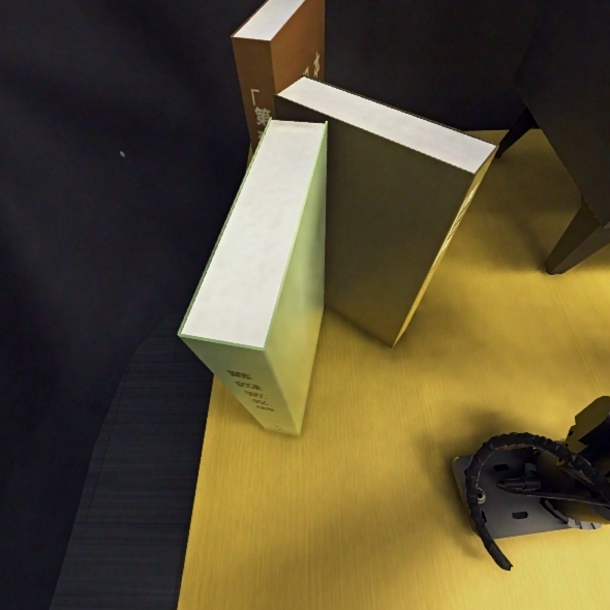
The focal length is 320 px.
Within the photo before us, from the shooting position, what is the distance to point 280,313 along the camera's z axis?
0.159m

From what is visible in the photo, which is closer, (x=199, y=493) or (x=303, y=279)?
(x=303, y=279)

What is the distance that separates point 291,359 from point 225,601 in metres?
0.261

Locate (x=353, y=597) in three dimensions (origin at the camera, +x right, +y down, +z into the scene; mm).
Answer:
(44, 266, 304)

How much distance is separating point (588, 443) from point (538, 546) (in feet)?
0.457

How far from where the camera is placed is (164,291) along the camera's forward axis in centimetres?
117.6

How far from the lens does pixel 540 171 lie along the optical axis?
0.579 metres

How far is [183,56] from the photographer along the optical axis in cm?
54.8

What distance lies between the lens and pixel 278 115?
258 mm

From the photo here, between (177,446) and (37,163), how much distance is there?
873 mm

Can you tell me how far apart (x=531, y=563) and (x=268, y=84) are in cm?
52.5

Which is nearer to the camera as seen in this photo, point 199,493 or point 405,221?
point 405,221

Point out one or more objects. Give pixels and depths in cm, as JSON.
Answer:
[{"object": "book", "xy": [241, 341], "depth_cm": 14.1}]

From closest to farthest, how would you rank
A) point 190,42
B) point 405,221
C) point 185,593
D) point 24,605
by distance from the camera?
point 405,221 < point 185,593 < point 190,42 < point 24,605

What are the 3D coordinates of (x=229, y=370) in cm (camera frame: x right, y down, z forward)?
(-4.2, 3.5, 17.8)

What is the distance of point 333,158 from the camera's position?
254mm

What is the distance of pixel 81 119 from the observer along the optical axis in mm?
593

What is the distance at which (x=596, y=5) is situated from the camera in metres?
0.357
